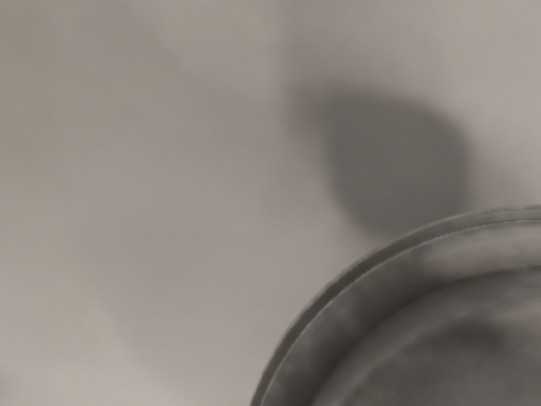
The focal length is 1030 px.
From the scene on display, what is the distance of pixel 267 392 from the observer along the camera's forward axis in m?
0.156

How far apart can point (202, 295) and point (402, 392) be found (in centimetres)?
11.8

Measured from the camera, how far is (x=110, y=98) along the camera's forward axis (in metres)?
0.249

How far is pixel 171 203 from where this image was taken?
0.252 m

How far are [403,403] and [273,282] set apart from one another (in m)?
0.113

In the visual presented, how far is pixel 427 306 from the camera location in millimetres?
148

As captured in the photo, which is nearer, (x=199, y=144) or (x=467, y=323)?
(x=467, y=323)

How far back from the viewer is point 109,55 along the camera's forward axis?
24.7cm

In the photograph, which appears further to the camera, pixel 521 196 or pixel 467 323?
pixel 521 196

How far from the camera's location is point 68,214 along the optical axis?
253mm

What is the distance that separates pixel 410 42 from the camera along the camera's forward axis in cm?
24.4

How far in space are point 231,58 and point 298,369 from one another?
0.111m

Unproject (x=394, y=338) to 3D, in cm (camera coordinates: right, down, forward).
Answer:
(1.8, 1.9, 14.5)

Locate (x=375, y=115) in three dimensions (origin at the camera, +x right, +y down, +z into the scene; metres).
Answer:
(0.025, -0.021, 0.247)

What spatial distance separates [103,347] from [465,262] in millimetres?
132

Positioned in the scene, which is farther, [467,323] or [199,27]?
[199,27]

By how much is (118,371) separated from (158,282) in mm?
25

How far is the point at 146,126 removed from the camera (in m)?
0.249

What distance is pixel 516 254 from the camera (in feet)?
0.488

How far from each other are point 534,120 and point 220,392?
0.337 ft

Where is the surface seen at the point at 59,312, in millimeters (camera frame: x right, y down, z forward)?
(-52, 27, 257)
